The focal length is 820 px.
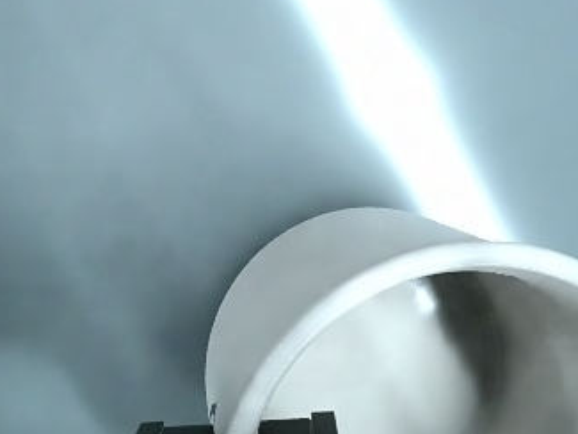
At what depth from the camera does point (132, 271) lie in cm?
23.9

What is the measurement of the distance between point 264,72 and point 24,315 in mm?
98

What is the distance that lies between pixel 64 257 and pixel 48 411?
0.147 ft

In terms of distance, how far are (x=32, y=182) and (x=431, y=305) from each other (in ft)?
0.387

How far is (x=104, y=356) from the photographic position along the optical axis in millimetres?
241

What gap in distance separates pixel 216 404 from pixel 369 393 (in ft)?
0.221

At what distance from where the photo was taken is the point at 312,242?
0.193 m

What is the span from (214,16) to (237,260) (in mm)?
71

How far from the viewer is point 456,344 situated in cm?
23.7

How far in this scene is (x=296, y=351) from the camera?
14.2 centimetres

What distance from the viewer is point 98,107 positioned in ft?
0.758

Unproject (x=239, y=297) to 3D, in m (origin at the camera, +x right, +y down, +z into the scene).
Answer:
(-0.012, 0.019, 0.202)

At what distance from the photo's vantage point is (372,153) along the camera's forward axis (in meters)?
0.243

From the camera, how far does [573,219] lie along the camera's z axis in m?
0.254

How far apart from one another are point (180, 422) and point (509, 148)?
128mm

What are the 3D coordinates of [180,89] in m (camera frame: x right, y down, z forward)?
(-0.031, -0.037, 0.233)

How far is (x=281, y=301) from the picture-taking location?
168 mm

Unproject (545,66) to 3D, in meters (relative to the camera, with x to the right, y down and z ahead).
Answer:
(0.078, -0.046, 0.247)
